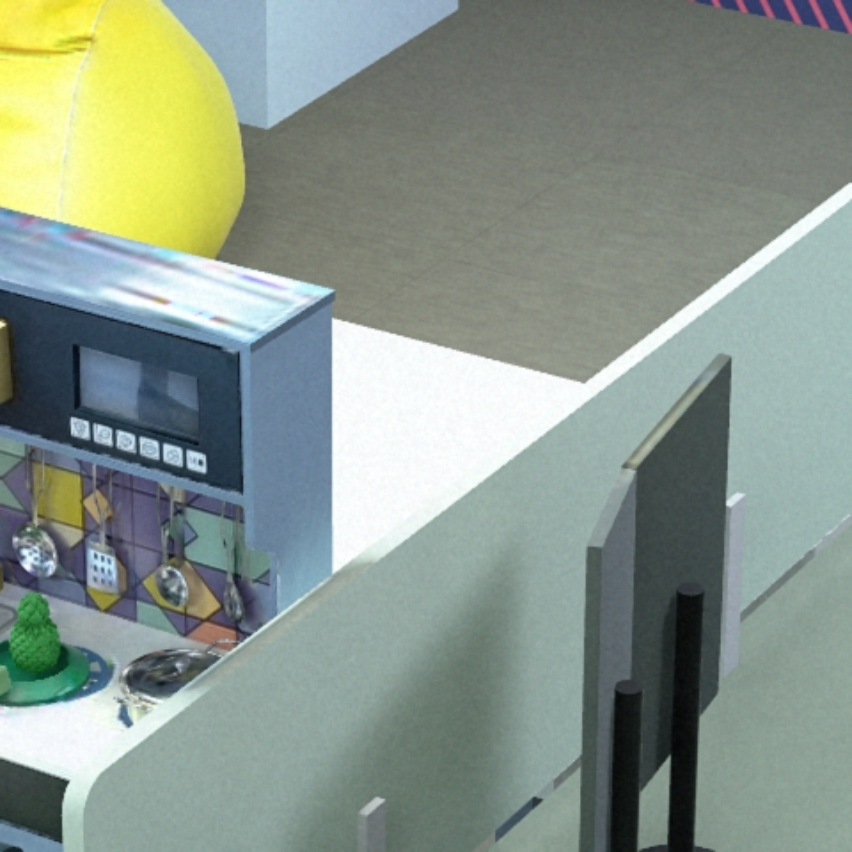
the green pineapple grasp width: 0.04 meters
object length the green pineapple: 0.07 meters
